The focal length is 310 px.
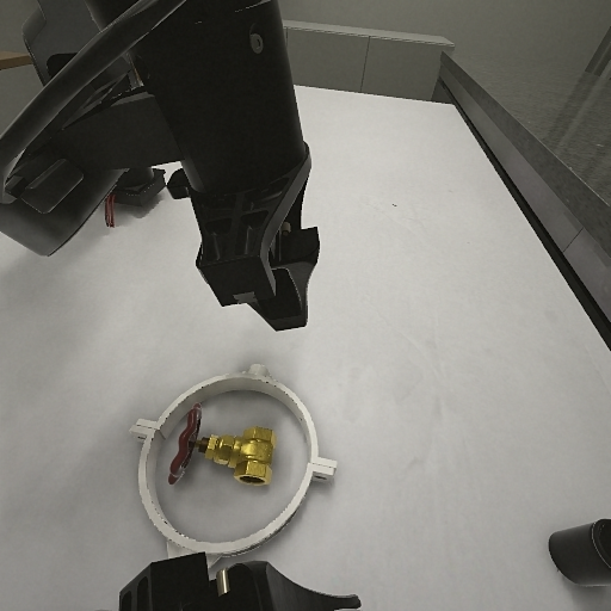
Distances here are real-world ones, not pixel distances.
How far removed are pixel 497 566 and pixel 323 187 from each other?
0.528 m

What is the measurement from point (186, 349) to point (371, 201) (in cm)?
39.7

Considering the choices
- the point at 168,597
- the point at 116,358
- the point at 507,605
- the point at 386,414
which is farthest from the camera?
the point at 116,358

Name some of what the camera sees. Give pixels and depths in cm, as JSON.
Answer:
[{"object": "white pipe clamp", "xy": [173, 413], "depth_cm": 23.2}, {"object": "brass valve", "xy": [260, 442], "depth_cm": 21.6}]

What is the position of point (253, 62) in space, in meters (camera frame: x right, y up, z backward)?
(-0.017, 0.081, -0.102)

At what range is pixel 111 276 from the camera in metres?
0.355

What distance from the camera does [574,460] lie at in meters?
0.244

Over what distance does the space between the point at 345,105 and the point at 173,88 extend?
104.6cm

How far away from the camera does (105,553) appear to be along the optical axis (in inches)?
7.33

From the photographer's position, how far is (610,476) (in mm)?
237

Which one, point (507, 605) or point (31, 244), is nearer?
point (31, 244)

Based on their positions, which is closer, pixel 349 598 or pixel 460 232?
pixel 349 598

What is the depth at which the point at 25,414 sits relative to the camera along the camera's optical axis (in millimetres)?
240

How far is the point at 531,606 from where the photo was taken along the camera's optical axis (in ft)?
0.598

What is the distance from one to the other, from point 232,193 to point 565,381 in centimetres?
35.0

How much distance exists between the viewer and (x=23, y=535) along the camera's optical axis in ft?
0.622

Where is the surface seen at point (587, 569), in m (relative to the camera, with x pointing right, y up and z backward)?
(0.163, -0.153, -0.177)

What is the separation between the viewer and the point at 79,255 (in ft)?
1.236
